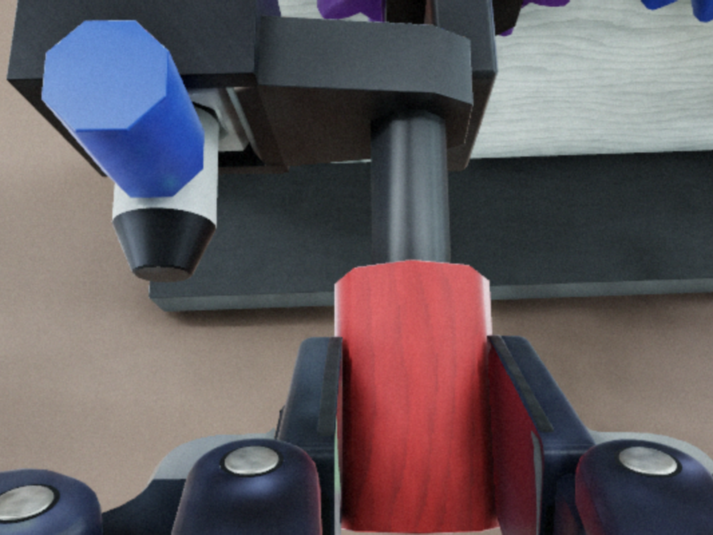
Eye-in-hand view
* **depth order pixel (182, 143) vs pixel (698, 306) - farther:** Pixel (698, 306).
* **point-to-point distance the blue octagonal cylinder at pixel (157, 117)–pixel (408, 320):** 4.2 cm.
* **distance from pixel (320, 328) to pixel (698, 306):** 14.4 cm.
